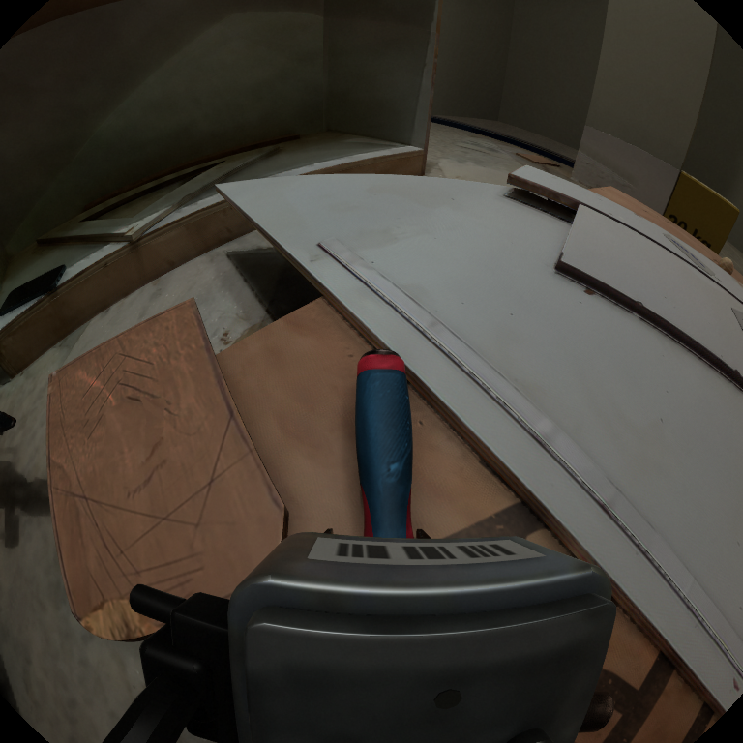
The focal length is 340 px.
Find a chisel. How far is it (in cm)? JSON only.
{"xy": [392, 470], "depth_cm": 17.5}
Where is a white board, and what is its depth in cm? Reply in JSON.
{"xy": [700, 304], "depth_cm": 29.5}
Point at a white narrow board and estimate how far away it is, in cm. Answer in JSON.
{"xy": [547, 184], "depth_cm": 45.5}
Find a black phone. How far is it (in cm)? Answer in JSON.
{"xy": [37, 289], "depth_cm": 38.1}
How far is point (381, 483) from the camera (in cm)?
17.2
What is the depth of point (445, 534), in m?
0.18
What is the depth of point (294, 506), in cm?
18.7
